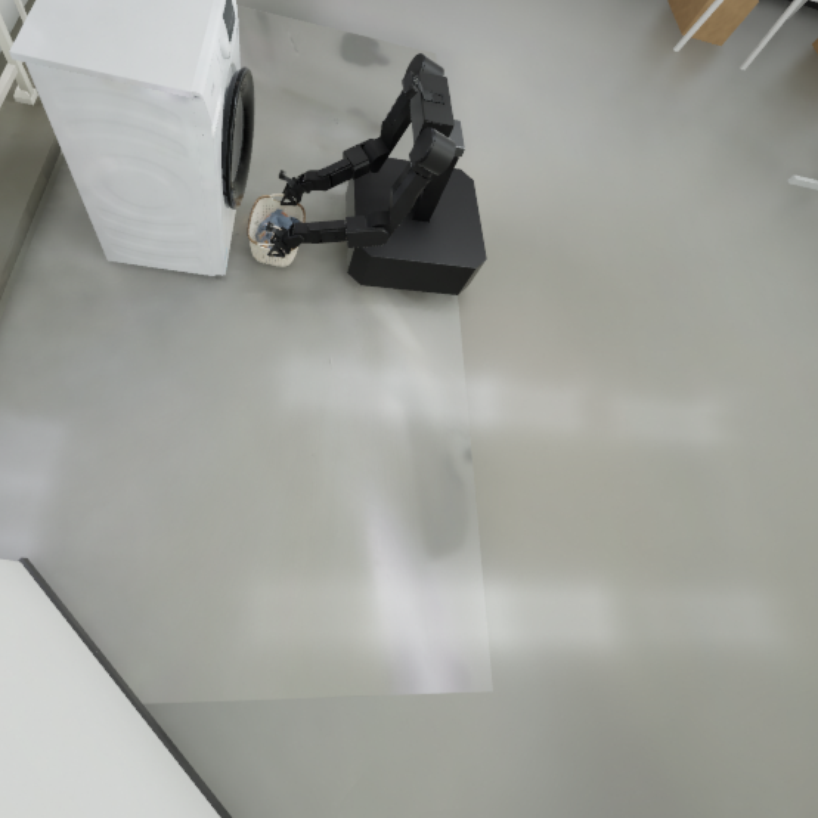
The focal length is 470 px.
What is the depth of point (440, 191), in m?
1.97
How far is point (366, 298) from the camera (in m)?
2.20
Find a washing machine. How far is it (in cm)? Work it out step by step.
Position in the image: (155, 191)
Opposite edges: (50, 121), (253, 121)
Span in pixels = 253 - 50 = 203 px
Real span ≈ 74.4 cm
Depth = focal length * real span / span in pixels = 470 * 74.4 / 203 = 172.3 cm
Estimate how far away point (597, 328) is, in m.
2.44
